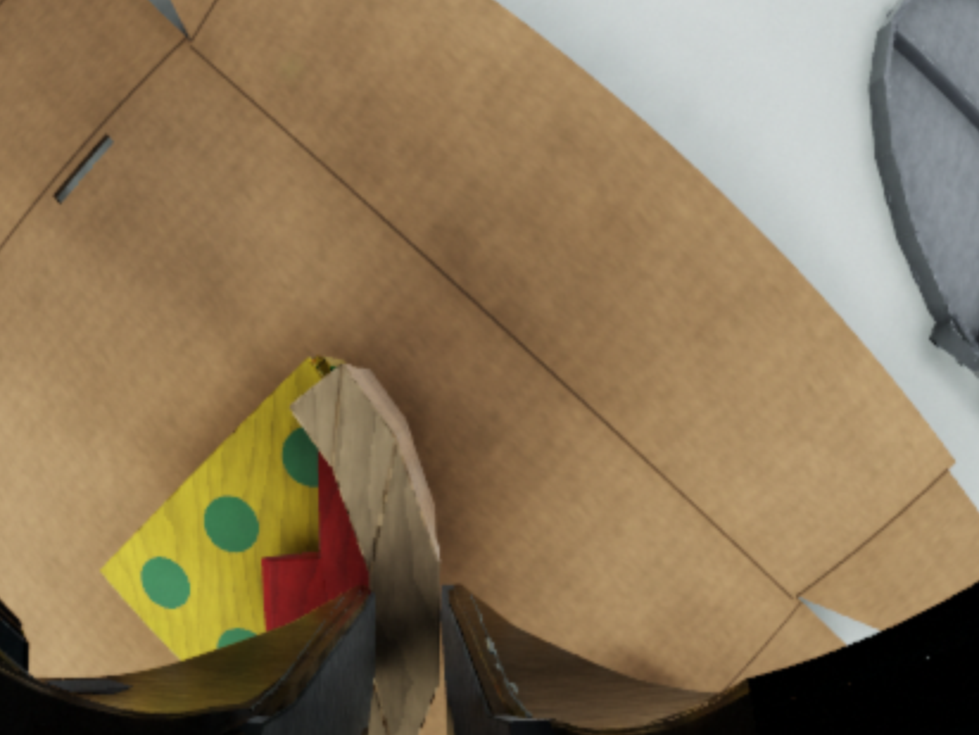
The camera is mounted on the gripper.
Figure out whether the pan near <970, 55> lies left or right of the hand.
(A) right
(B) left
Answer:
(A) right
fingertips to the pan near <970, 55>, forward component along the gripper's pointing direction only?
(A) 204 mm
(B) 354 mm
(C) 68 mm
(D) 118 mm
Answer:
(D) 118 mm
you need to point at the pan near <970, 55> - up or down in your camera picture?
(A) down
(B) up
Answer:
(B) up
